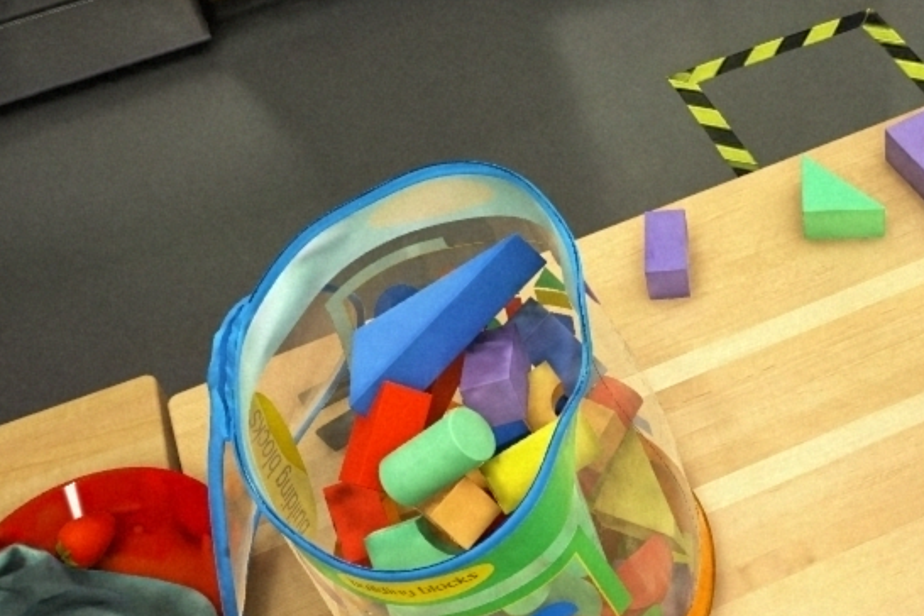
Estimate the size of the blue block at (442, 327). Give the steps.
Physical span: about 15.5 cm
Edge pixels: (350, 384), (543, 267)
Span in the image = sqrt((543 - 350)^2 + (384 - 267)^2) = 226 px
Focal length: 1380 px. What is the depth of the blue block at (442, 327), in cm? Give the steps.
Depth = focal length * physical span / span in the image = 1380 * 15.5 / 226 = 94.6 cm
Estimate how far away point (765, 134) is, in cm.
289.3
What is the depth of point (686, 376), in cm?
118.3
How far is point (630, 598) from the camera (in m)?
0.90
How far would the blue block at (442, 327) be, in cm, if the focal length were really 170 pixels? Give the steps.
Depth = focal length * physical span / span in the image = 170 * 15.5 / 226 = 11.7 cm
